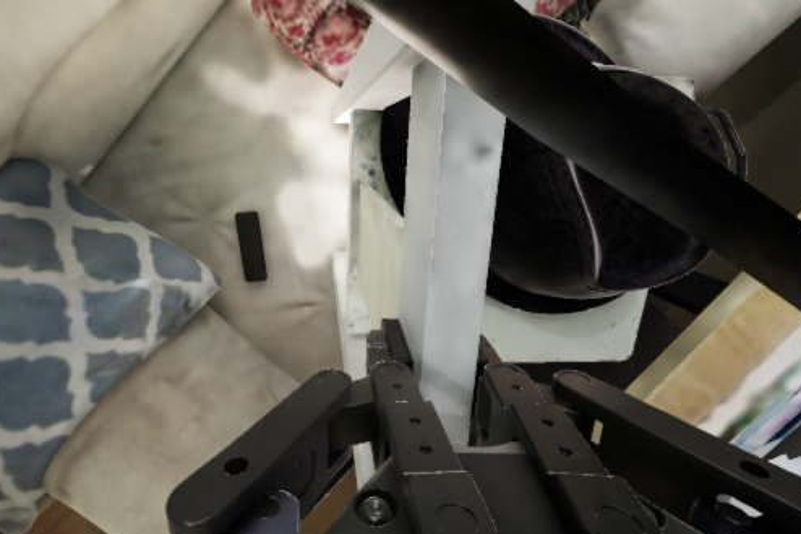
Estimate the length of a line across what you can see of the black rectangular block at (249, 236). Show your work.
Real span ≈ 12.2 cm
Endpoints: (246, 211), (256, 282)
Apparent span = √((256 − 246)² + (282 − 211)²) = 72 px
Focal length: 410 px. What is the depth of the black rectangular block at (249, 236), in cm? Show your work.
Depth = focal length × real span ÷ apparent span = 410 × 12.2 ÷ 72 = 69.5 cm
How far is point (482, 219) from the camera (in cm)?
11.3
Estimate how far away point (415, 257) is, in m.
0.133
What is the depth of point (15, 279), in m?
0.472
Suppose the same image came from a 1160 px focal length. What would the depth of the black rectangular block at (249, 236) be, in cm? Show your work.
Depth = focal length × real span ÷ apparent span = 1160 × 12.2 ÷ 72 = 196.6 cm
